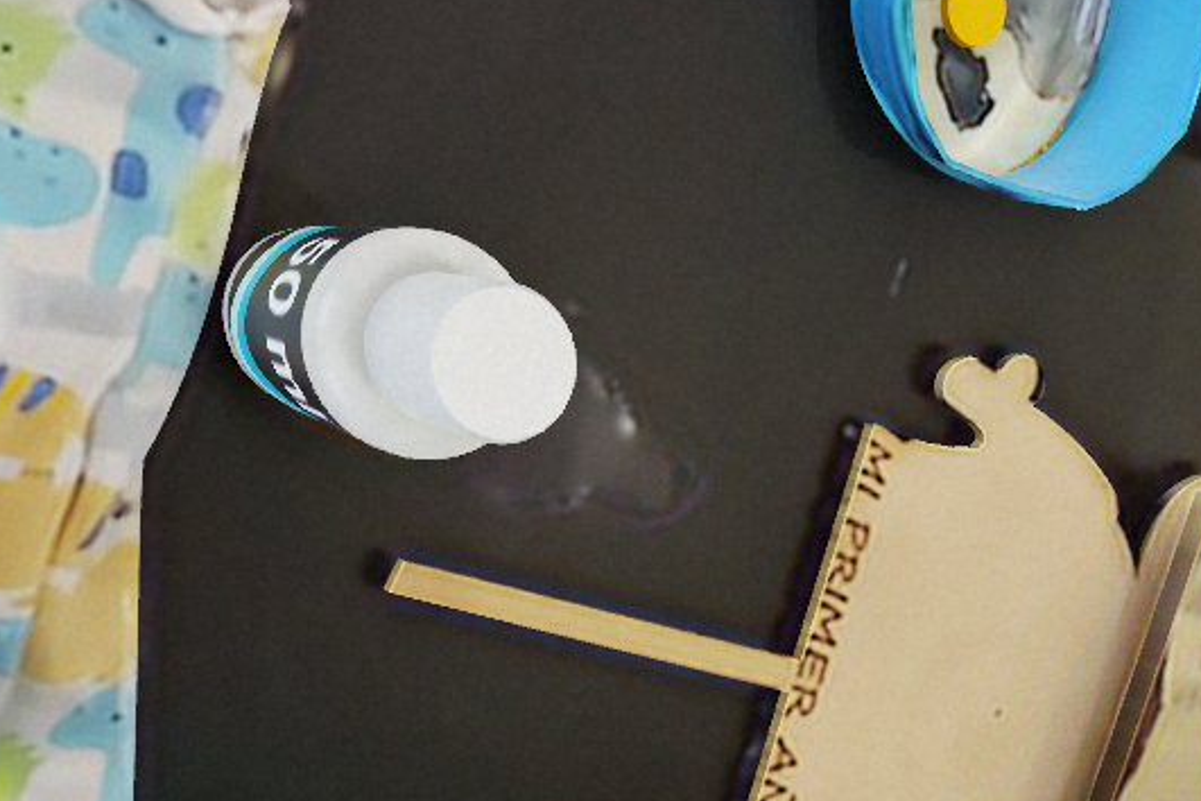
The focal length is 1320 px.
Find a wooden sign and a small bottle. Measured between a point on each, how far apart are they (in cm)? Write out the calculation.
Wooden sign: pixel (962, 709), depth ~ 31.5 cm
Small bottle: pixel (313, 331), depth ~ 18.5 cm
Gap in the image plane ~ 16.1 cm
Depth gap = 31.5 - 18.5 = 13.0 cm
Distance = sqrt(gap in the image plane**2 + depth gap**2) = sqrt(16.1**2 + 13.0**2) = 20.7 cm
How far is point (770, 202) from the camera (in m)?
0.283
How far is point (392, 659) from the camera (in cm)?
25.7
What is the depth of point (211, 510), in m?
0.240
